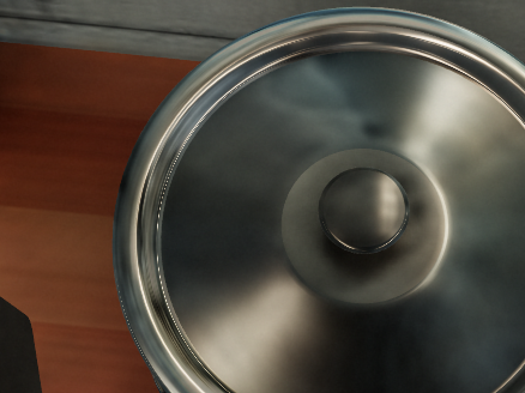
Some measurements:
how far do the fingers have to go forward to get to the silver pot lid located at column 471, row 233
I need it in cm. Something like 7.4 cm.
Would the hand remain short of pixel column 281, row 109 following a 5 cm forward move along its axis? yep
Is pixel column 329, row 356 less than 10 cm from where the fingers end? yep
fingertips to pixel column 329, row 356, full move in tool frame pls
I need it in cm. In the tool frame, the offset from the fingertips to pixel column 329, row 356 is 0.6 cm to the left, 3.5 cm down and 5.9 cm forward.
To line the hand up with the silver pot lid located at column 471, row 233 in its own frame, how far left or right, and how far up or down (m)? It's 0.021 m to the right and 0.016 m down.
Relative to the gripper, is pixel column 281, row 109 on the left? yep
